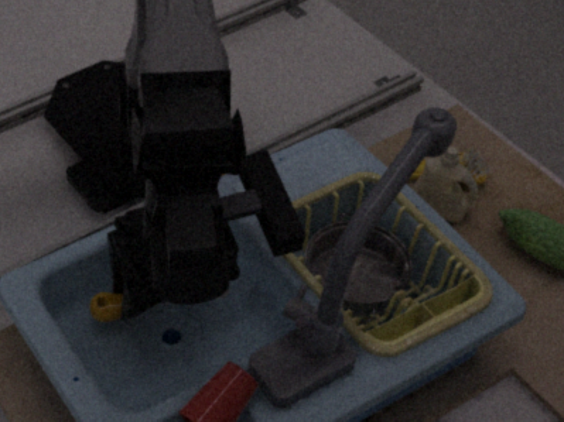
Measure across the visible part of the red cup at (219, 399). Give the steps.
Physical size ~ 3.6 cm
Opposite edges: (204, 385), (237, 417)
Size in pixels = sqrt((237 - 204)**2 + (417 - 385)**2) = 46 px
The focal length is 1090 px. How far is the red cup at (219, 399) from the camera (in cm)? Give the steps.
Depth = focal length * physical size / size in pixels = 1090 * 3.6 / 46 = 85.3 cm
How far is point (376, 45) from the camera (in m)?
1.364
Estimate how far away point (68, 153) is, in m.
1.234
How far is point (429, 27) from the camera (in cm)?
256.1
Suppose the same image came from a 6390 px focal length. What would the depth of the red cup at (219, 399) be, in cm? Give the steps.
Depth = focal length * physical size / size in pixels = 6390 * 3.6 / 46 = 500.1 cm
